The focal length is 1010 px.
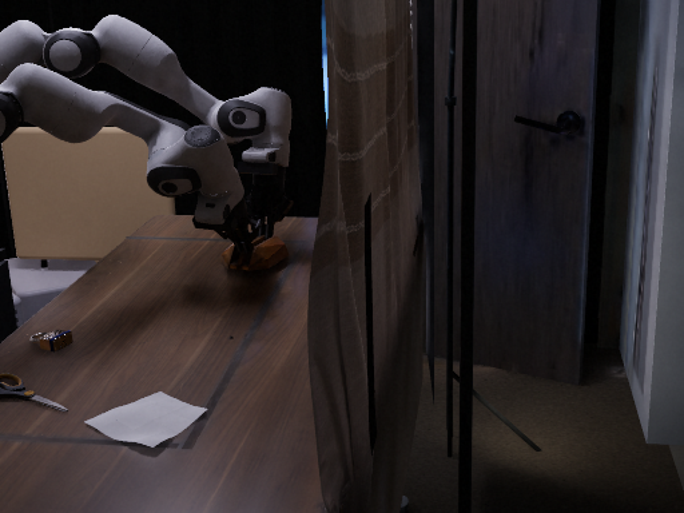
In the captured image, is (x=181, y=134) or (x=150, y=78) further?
(x=150, y=78)

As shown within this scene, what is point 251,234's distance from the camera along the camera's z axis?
2.21 m

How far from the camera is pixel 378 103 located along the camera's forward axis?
166.5cm

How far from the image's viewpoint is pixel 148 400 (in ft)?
5.49

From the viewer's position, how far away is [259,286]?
2.20 meters

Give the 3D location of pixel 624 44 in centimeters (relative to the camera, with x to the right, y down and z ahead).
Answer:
(100.8, -75.6, 360.3)

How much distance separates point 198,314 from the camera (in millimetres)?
2048

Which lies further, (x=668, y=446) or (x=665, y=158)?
(x=668, y=446)

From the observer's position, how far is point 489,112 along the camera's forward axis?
3525mm

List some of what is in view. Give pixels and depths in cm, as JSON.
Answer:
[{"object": "white sheet", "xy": [135, 417], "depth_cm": 161.2}, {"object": "brown wooden block holder", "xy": [278, 251], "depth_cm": 230.8}, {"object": "grey scissors", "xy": [19, 393], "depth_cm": 169.6}]

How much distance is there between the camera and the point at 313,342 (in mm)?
1240

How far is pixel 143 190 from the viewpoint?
3218 millimetres

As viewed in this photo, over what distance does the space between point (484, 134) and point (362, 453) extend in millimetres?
2274

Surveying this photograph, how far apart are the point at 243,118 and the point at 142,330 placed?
1.924 feet

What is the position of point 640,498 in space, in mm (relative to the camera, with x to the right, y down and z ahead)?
(868, 705, 2935)

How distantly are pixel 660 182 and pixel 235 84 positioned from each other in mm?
1606

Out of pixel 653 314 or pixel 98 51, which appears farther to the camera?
pixel 653 314

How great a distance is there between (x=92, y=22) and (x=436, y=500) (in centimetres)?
218.3
